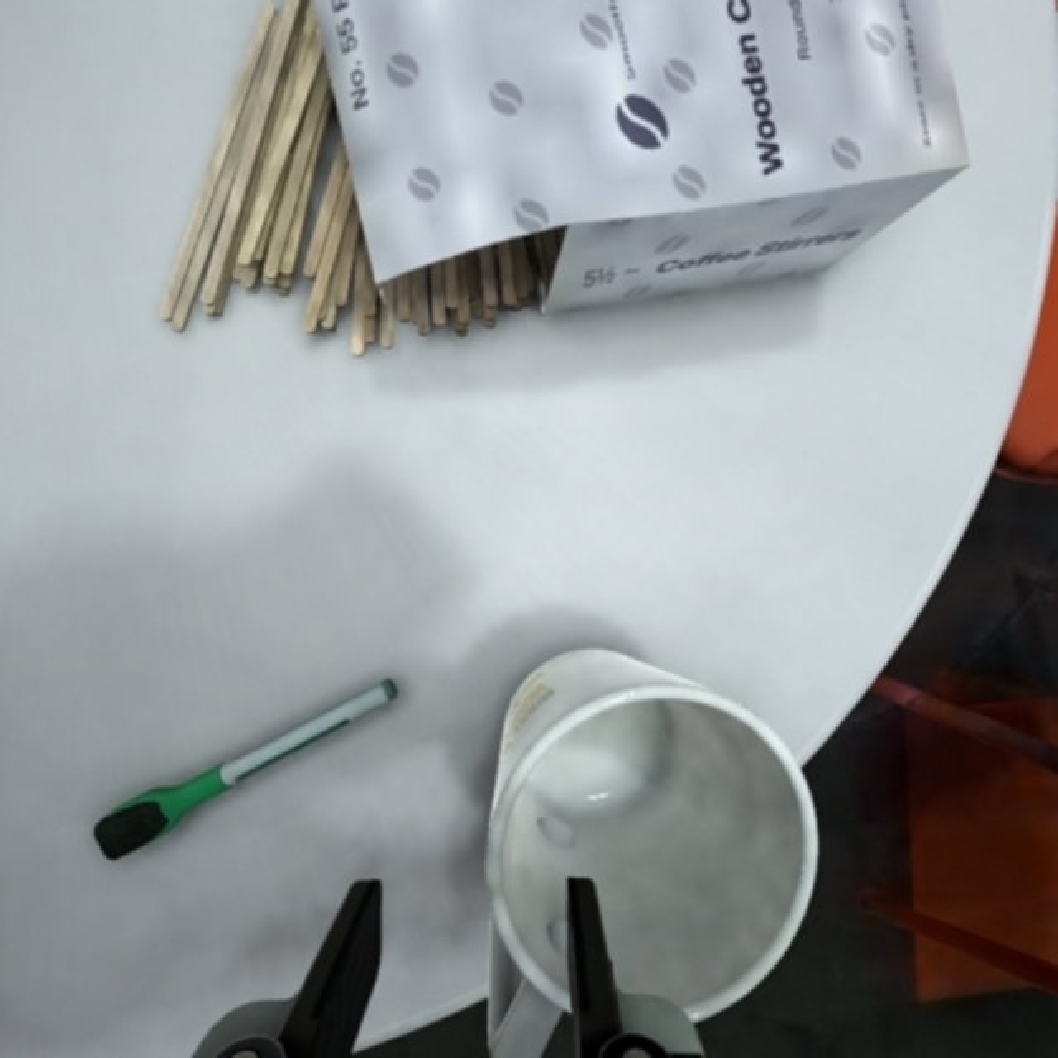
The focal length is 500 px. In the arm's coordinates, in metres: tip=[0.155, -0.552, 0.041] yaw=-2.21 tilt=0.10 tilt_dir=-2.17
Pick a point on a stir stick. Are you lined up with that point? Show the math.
Stir stick: at (205, 243)
Spot straight below the gripper: (475, 730)
Offset right in the picture ≈ -0.112 m
Offset up in the picture ≈ 0.207 m
Picture right, in the arm's axes = (cos(yaw), sin(yaw)) = (cos(-2.21), sin(-2.21)) = (-0.597, -0.803)
Picture up, in the arm's axes = (-sin(yaw), cos(yaw)) = (0.803, -0.597)
Move = offset right × picture right + offset up × picture up = -0.112 × (-0.597, -0.803) + 0.207 × (0.803, -0.597) = (0.233, -0.034) m
Goal = tip + move = (0.155, -0.552) + (0.233, -0.034) = (0.388, -0.586) m
Length of the move = √(0.233² + (-0.034)²) = 0.235 m
Lined up (within 0.02 m)? 0.235 ≥ 0.02, so no
